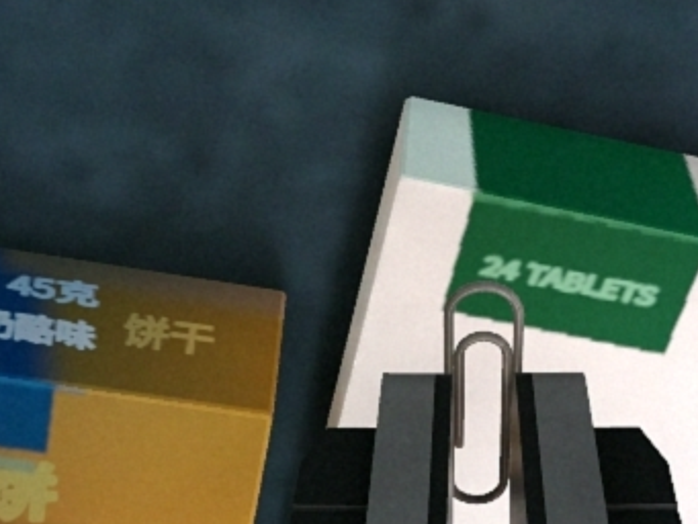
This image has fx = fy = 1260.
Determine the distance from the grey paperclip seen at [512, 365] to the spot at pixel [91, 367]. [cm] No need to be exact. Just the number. 7
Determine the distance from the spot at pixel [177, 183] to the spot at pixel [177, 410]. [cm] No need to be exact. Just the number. 3
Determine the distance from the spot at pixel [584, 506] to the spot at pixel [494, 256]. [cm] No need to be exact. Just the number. 6
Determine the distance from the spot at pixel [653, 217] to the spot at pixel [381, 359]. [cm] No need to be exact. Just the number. 4
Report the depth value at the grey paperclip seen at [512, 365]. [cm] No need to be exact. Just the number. 12
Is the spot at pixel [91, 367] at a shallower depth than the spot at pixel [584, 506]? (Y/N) N
